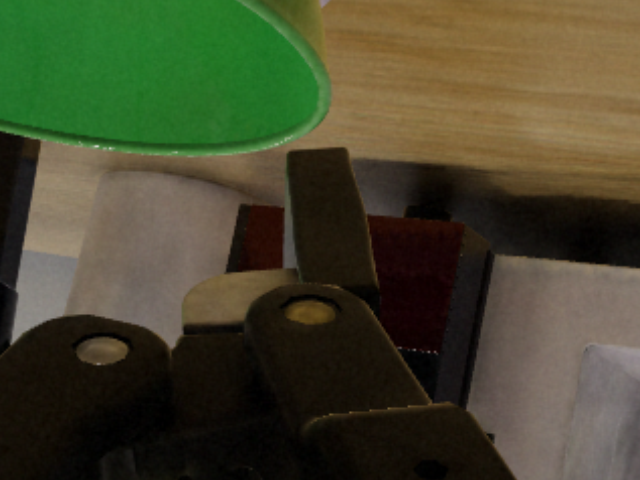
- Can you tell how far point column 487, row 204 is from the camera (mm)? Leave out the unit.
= 621
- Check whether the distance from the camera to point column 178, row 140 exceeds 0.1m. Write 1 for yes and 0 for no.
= 1
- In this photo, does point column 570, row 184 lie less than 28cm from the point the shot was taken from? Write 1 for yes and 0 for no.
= 0
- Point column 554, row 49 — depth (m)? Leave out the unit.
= 0.437
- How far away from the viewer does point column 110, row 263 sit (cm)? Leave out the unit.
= 66.8
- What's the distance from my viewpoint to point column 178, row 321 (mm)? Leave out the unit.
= 655
